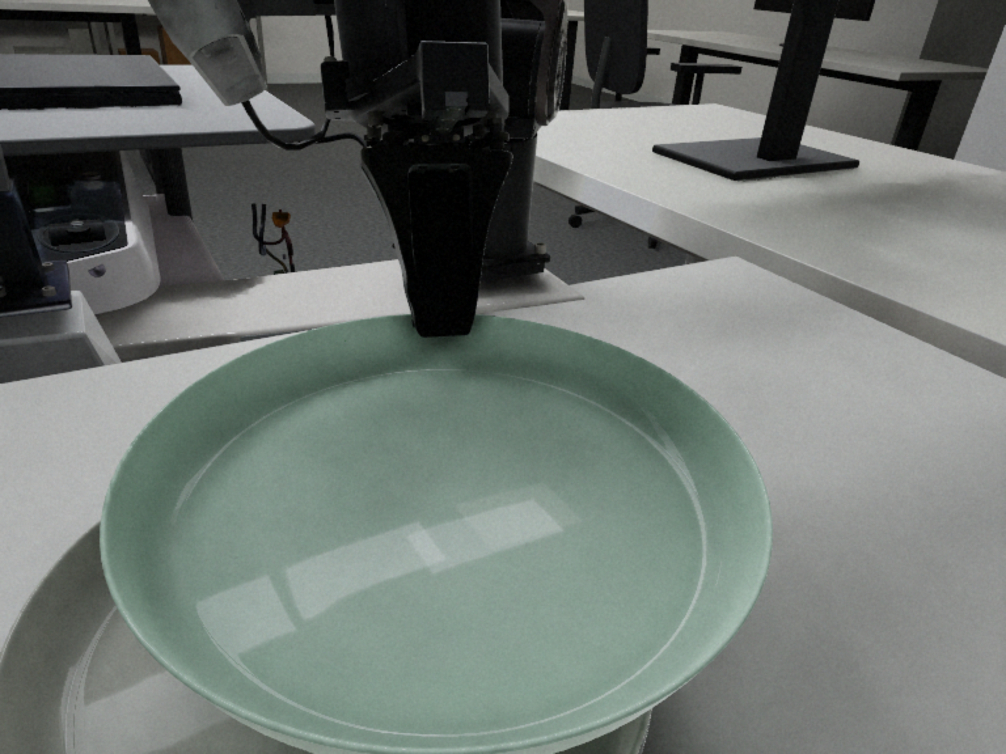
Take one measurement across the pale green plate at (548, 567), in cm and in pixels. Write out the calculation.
Actual size: about 17.8 cm
Edges: (99, 534), (772, 534)
Size in pixels = 772 - 99 = 673 px
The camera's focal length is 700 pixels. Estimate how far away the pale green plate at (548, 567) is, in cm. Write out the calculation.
Distance = focal length * actual size / size in pixels = 700 * 17.8 / 673 = 18.5 cm
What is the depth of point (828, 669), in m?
0.238
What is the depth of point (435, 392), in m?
0.268
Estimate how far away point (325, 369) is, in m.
0.269
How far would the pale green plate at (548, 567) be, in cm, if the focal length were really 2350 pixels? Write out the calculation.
Distance = focal length * actual size / size in pixels = 2350 * 17.8 / 673 = 62.2 cm
